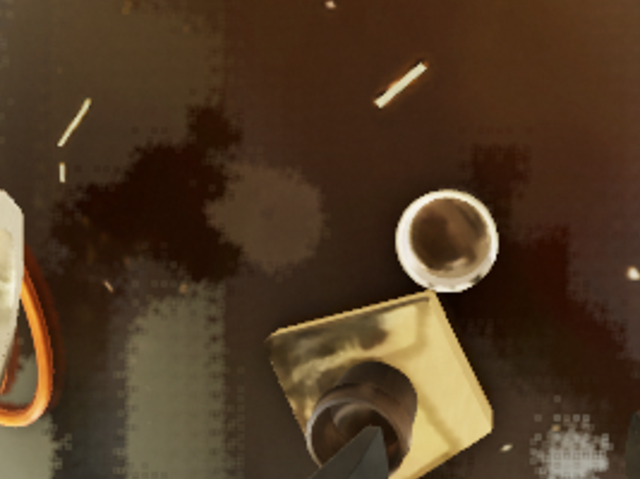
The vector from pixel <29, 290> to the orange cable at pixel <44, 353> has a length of 3.2 cm.
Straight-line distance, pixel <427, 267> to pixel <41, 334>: 20.5 cm.
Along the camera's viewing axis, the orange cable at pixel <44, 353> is 25.8 cm out.
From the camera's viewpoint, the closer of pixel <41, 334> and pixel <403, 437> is pixel <403, 437>.
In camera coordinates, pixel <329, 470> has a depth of 8.6 cm.
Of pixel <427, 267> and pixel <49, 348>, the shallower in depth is pixel <427, 267>.
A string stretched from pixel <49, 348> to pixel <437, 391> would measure 20.5 cm.
